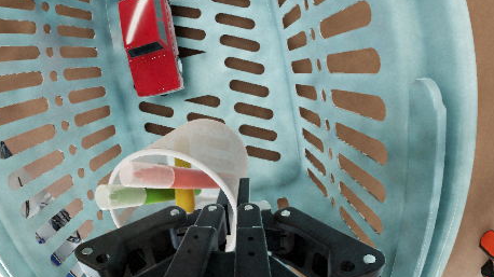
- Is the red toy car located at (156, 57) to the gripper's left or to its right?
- left
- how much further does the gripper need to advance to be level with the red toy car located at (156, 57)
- 4.8cm
